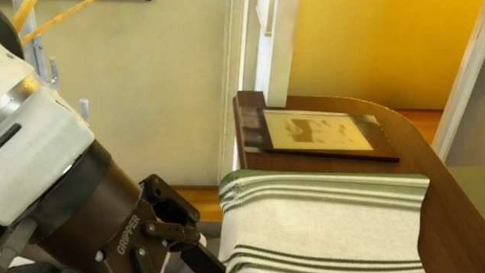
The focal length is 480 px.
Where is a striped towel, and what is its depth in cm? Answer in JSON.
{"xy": [340, 261], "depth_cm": 59.4}
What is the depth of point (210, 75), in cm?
213.6
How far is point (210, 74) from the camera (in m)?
2.131
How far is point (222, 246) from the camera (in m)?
0.646
